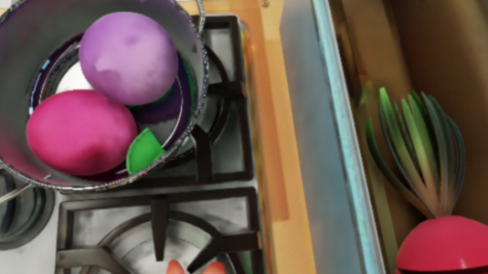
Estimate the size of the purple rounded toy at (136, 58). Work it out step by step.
True span ≈ 6.1 cm
Edges: (79, 58), (177, 58)
Span in pixels = 177 - 79 = 98 px
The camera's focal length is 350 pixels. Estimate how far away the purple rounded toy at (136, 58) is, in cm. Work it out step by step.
Distance = focal length * true span / span in pixels = 350 * 6.1 / 98 = 21.8 cm
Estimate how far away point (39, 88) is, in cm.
24.9
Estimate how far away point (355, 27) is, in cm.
20.1
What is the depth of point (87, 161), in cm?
20.8
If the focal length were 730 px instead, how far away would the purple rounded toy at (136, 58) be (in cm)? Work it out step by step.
Distance = focal length * true span / span in pixels = 730 * 6.1 / 98 = 45.4 cm
